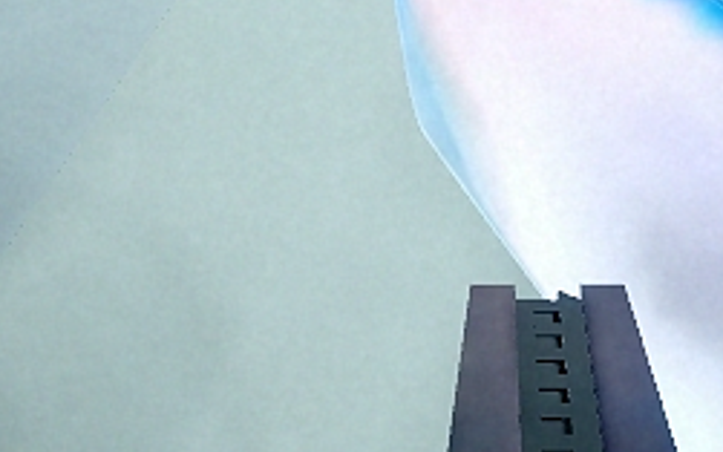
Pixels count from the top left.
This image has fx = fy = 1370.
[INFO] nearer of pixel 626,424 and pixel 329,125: pixel 626,424
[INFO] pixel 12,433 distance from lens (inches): 8.5
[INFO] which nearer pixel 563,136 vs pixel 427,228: pixel 563,136
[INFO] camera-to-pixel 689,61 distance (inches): 4.0
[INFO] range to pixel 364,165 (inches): 9.5
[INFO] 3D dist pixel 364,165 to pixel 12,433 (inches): 2.8
